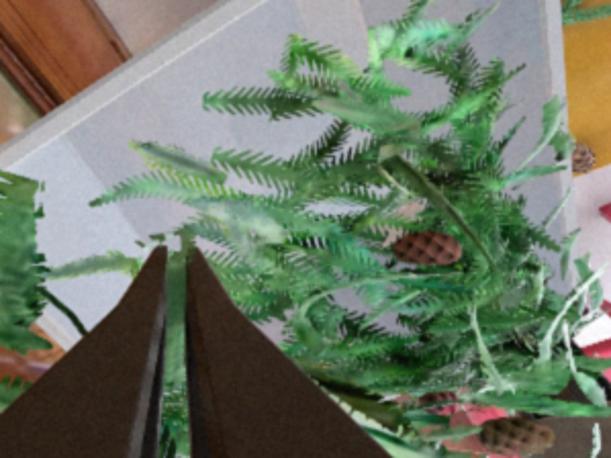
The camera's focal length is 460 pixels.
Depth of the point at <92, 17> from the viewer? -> 618 mm.
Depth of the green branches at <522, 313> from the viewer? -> 214 mm.
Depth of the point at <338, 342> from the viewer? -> 222 mm.
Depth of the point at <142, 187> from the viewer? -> 176 mm.
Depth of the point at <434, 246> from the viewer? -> 205 mm.
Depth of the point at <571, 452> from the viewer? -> 487 mm.
